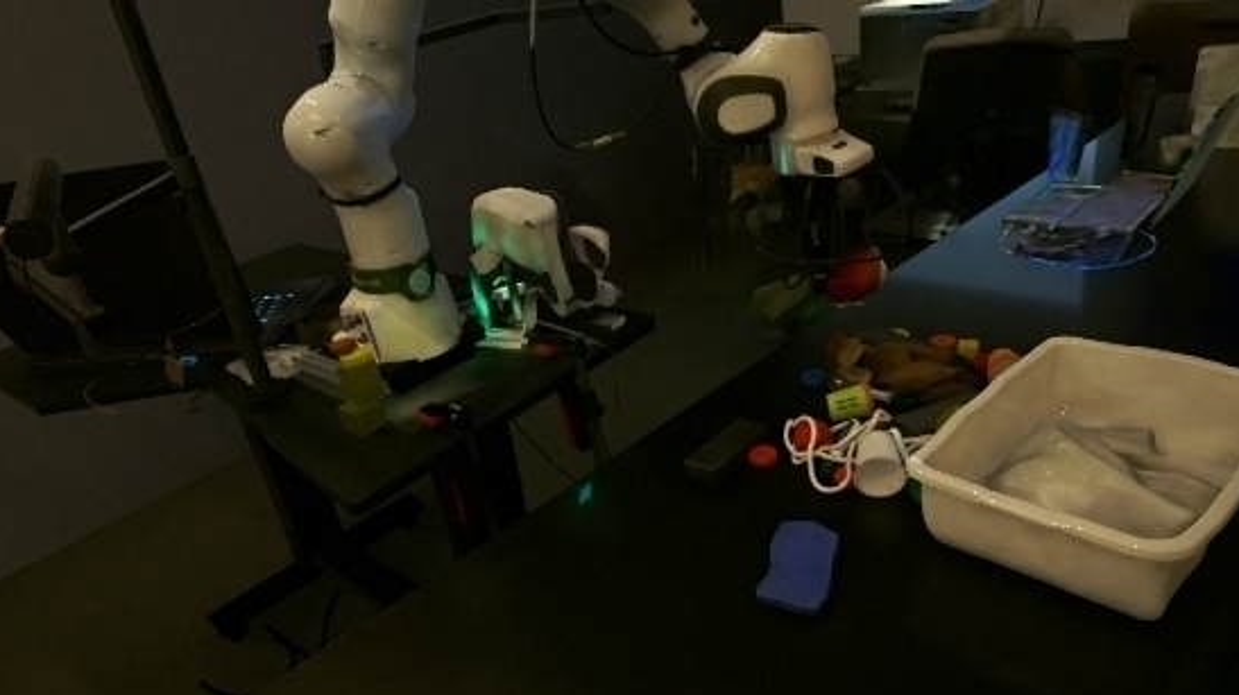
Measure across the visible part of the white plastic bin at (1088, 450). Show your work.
True size ≈ 27.3 cm
Edge pixels: (967, 403), (1238, 508)
Size in pixels = √((1238 − 967)² + (508 − 403)²) = 291 px
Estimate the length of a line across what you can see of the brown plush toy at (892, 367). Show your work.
True size ≈ 20.5 cm
Edge pixels: (827, 359), (978, 379)
Size in pixels = √((978 − 827)² + (379 − 359)²) = 152 px
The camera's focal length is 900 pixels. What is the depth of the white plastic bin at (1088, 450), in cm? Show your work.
Distance from the camera = focal length × true size ÷ size in pixels = 900 × 27.3 ÷ 291 = 84.4 cm
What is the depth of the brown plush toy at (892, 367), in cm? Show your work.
Distance from the camera = focal length × true size ÷ size in pixels = 900 × 20.5 ÷ 152 = 121.4 cm
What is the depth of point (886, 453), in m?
1.031
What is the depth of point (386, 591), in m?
1.946
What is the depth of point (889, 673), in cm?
82.6
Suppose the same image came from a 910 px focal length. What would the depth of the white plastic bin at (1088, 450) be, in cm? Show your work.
Distance from the camera = focal length × true size ÷ size in pixels = 910 × 27.3 ÷ 291 = 85.4 cm
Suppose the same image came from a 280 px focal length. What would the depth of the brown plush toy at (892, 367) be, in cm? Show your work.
Distance from the camera = focal length × true size ÷ size in pixels = 280 × 20.5 ÷ 152 = 37.8 cm
